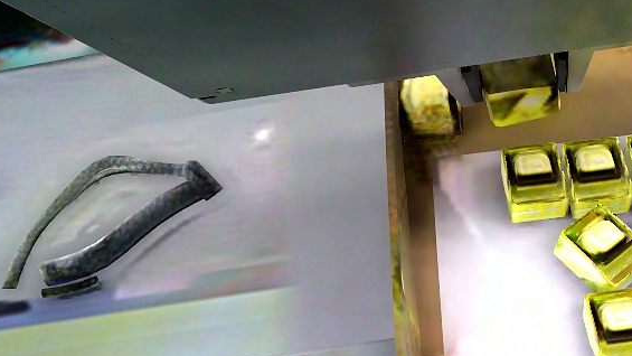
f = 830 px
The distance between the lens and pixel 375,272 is 45 cm.
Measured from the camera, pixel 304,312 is 45 cm away.
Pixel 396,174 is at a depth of 30 cm.
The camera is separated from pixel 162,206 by 51 cm.
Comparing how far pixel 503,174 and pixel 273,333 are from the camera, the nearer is pixel 503,174.
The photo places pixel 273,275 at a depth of 47 cm.
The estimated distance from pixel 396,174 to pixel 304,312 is 17 cm.
